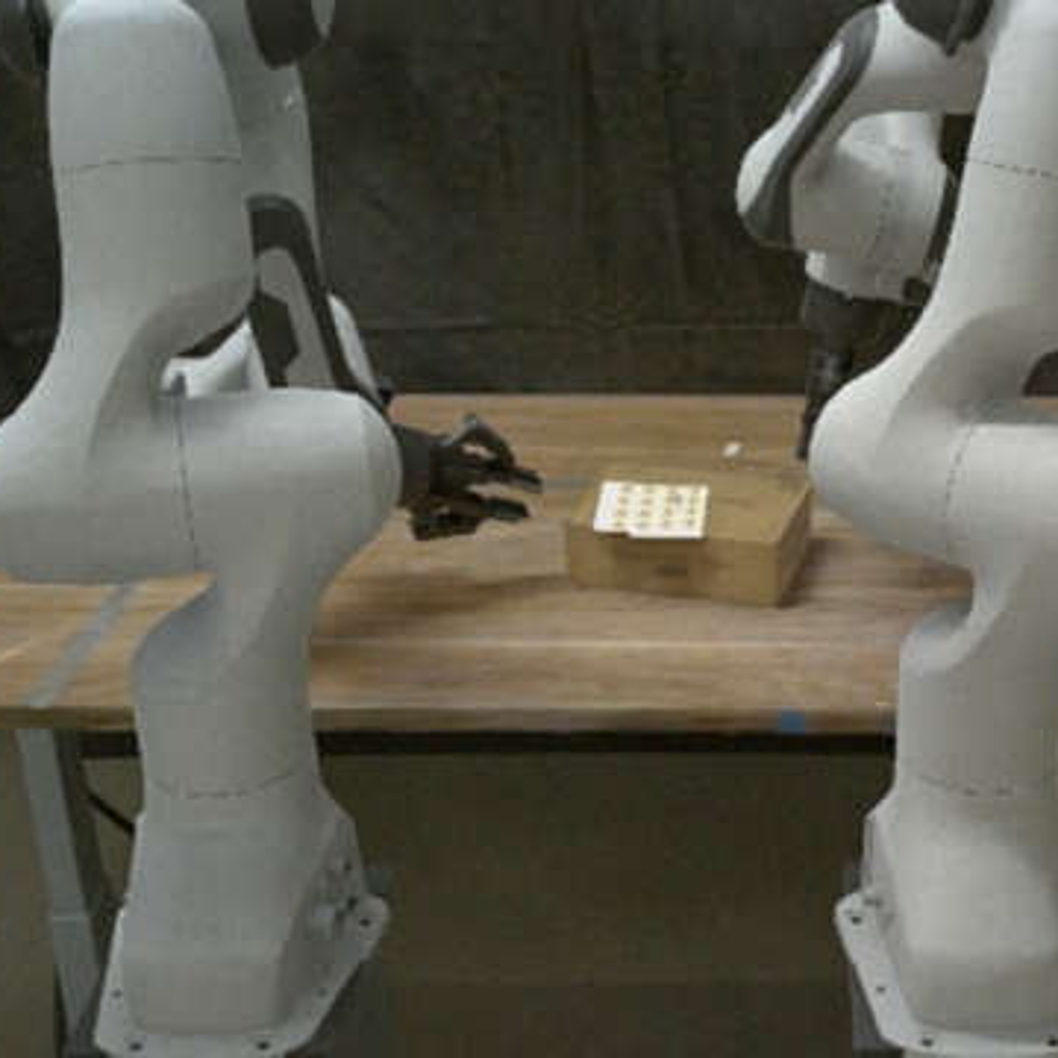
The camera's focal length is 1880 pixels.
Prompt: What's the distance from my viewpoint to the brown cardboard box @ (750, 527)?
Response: 1.76 m

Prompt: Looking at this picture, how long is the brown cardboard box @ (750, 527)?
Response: 0.24 m

